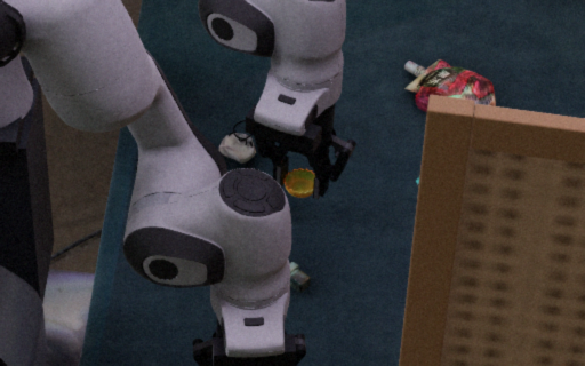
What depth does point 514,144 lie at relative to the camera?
1.348 m

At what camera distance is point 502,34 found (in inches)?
113.91

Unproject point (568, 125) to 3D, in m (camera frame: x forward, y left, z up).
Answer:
(1.334, -0.183, 0.038)

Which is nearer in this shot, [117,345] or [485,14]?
[117,345]

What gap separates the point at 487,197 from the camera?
1.400m

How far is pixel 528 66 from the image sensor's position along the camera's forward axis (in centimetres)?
284.6

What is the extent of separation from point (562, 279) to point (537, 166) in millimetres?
113

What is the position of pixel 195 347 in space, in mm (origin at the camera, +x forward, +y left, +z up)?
(2288, 110, -187)

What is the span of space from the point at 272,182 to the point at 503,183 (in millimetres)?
758

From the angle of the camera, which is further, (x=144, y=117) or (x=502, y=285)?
(x=144, y=117)

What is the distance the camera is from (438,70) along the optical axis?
9.186 ft

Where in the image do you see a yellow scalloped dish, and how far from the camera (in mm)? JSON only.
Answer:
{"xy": [294, 182], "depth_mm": 2592}

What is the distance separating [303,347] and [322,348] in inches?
7.28

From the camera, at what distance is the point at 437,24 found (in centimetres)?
290.5

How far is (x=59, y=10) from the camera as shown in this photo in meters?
1.905

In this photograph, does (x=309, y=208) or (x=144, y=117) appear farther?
(x=309, y=208)

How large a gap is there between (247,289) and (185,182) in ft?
0.438

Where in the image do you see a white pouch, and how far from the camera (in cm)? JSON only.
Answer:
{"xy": [239, 142], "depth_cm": 269.2}

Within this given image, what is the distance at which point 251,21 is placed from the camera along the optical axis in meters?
2.355
